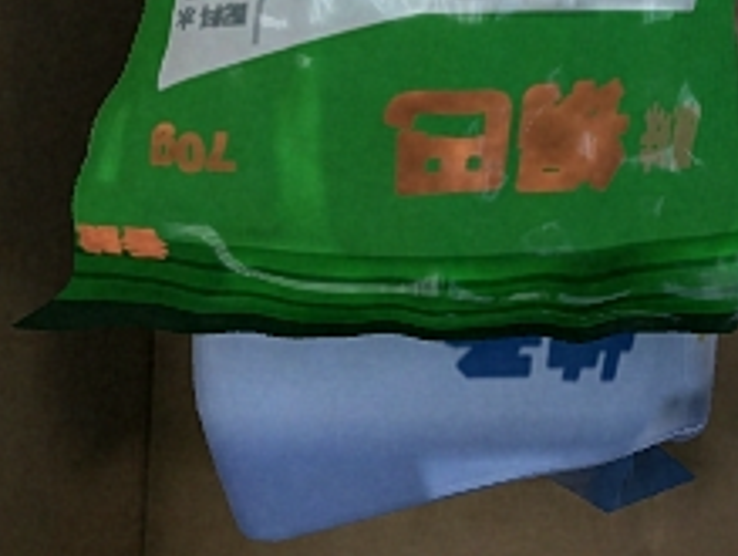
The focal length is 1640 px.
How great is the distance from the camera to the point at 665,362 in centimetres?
26.5

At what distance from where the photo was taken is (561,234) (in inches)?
9.57

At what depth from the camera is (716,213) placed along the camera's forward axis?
25.0 cm

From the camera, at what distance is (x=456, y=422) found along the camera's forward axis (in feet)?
0.88

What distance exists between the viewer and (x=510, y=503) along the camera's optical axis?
35.6 cm

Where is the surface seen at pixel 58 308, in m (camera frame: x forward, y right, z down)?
(0.252, -0.046, 0.004)

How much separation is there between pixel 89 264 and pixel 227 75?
0.04 metres

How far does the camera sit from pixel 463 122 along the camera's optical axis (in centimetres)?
23.4

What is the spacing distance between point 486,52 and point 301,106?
28 millimetres

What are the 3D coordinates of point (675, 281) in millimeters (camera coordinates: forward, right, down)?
(251, 47, 1)

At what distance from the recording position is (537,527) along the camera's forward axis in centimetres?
35.5

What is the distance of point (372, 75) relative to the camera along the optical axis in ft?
0.77

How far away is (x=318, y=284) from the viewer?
247mm

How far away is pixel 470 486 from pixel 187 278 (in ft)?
0.20

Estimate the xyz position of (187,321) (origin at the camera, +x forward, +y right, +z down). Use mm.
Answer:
(244, -26, 6)
